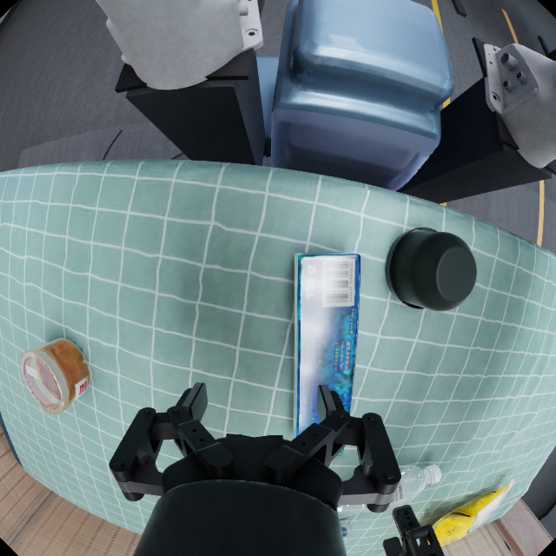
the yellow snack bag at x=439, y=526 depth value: 246 mm.
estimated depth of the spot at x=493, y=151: 255 mm.
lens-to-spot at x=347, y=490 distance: 88 mm.
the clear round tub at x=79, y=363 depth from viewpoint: 247 mm.
